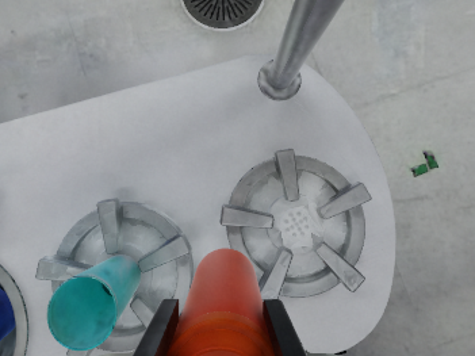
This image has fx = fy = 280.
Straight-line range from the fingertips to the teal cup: 199 mm.
